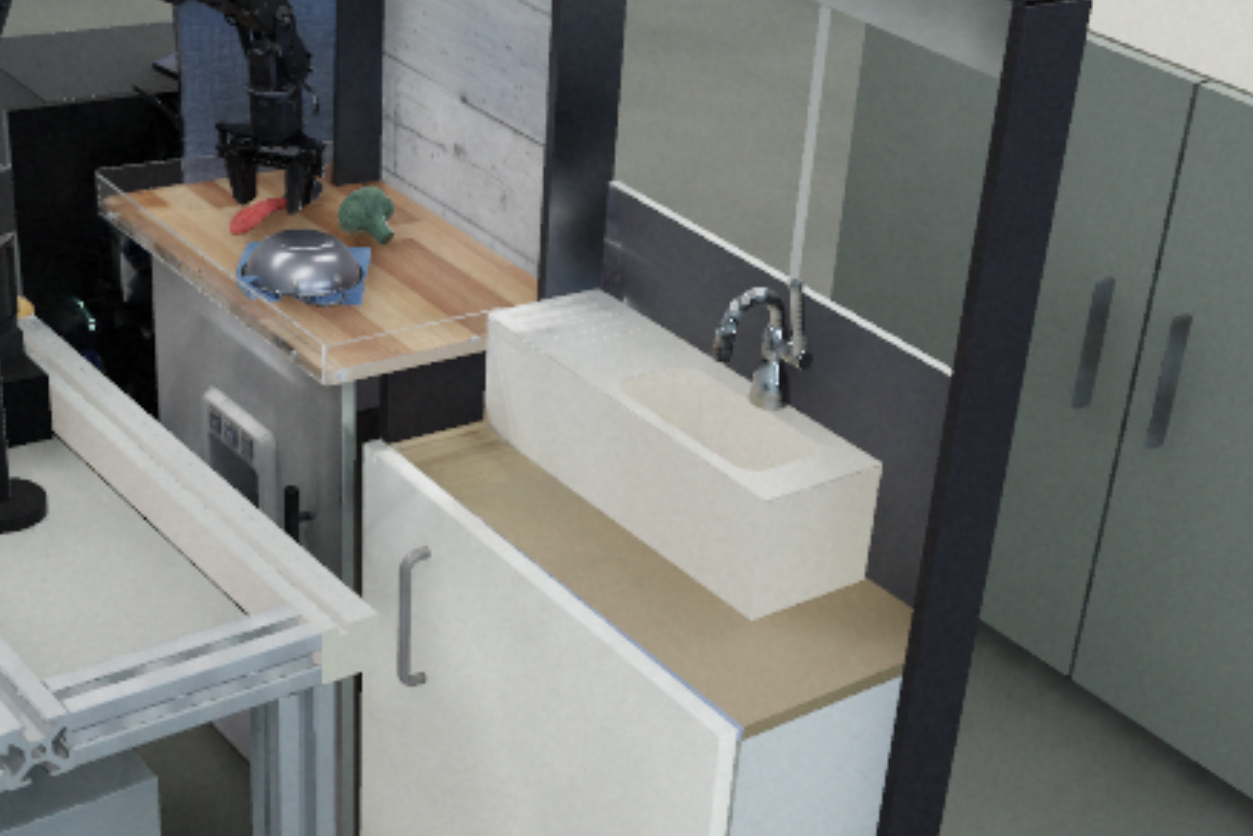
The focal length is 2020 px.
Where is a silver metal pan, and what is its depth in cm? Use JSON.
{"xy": [300, 251], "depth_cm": 163.4}
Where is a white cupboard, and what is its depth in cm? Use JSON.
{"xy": [478, 777], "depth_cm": 160.4}
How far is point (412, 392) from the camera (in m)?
1.607
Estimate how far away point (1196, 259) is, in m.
1.904
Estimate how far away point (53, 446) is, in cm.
148.2
